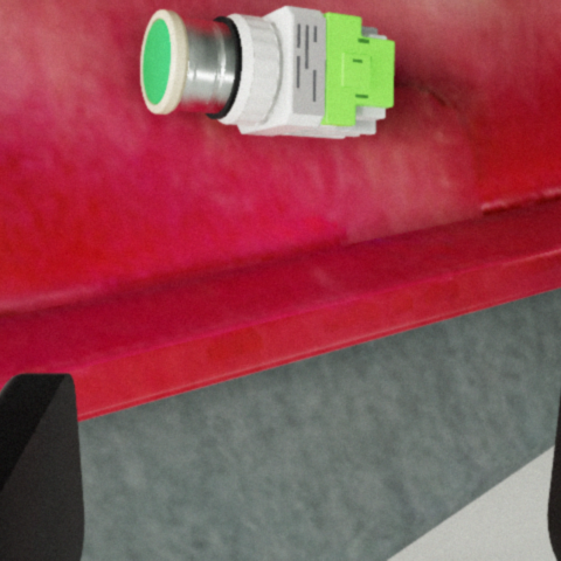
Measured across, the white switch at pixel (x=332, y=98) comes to 3 cm.
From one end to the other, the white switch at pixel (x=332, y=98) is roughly 7 cm.
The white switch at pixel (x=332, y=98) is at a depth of 22 cm.
